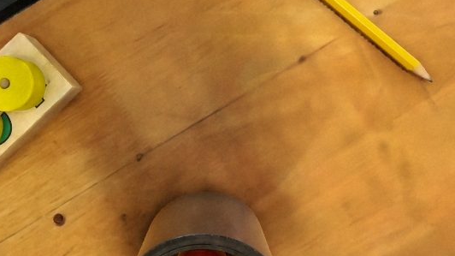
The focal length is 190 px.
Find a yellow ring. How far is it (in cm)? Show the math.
Position in the image: (21, 70)
Opposite edges: (11, 56), (11, 111)
Size in pixels = 111 - 56 = 55 px
Real size ≈ 3.5 cm
Depth = focal length * real size / size in pixels = 190 * 3.5 / 55 = 12.1 cm
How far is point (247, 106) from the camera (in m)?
0.146
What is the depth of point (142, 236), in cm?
14.7
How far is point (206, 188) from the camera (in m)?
0.146
